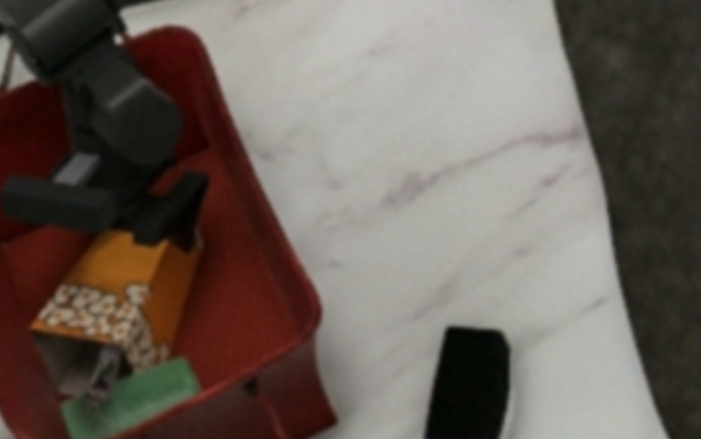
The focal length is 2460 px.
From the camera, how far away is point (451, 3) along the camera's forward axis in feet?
7.317

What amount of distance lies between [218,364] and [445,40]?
374 mm

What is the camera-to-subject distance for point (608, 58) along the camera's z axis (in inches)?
120.85

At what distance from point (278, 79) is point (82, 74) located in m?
0.357

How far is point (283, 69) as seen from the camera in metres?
2.232

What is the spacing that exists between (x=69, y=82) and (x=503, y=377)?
41.8cm

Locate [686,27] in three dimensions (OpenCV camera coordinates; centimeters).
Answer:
(41.8, -23.9, 306.9)

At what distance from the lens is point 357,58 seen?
221.9 cm

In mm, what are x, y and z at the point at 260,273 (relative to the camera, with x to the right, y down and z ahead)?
(-77, 46, 2105)

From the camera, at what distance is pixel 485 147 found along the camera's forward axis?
2.130m

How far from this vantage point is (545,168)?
82.81 inches

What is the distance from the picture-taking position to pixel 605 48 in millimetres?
3080

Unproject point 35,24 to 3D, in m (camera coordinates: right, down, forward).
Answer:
(-0.241, -0.149, 1.877)

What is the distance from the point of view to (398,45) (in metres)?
2.217

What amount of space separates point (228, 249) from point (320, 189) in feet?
0.317

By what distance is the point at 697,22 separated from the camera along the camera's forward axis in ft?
10.072

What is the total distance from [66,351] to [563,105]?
0.478 meters
